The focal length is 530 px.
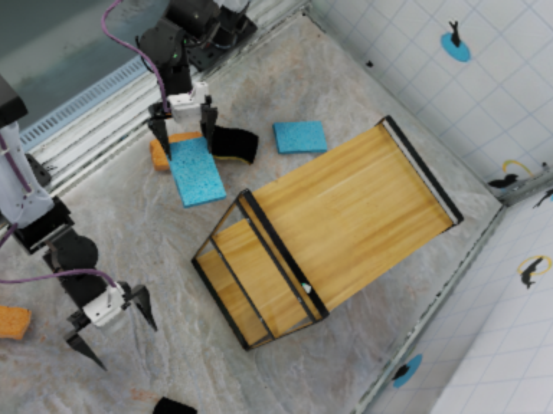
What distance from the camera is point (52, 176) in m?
1.027

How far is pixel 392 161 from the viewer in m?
0.858

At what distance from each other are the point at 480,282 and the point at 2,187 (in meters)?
0.946

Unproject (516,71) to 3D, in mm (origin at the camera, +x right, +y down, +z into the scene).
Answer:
(520, -295, 1180)

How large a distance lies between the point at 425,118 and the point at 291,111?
395 mm

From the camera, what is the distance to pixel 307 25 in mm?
1373

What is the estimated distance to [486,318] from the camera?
1.007 meters

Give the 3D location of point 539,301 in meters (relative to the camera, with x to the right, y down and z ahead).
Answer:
(0.435, 0.156, 0.903)

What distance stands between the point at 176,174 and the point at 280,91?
0.458m

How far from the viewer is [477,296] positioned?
1115 millimetres

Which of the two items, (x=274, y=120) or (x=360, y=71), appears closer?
(x=274, y=120)

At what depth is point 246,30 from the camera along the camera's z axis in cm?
127.5

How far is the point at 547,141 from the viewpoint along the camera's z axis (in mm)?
1239

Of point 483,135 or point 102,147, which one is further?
point 483,135

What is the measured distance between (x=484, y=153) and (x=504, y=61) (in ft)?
0.875

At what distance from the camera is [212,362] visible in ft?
3.268

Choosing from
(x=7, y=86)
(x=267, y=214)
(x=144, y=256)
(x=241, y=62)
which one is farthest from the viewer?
(x=241, y=62)
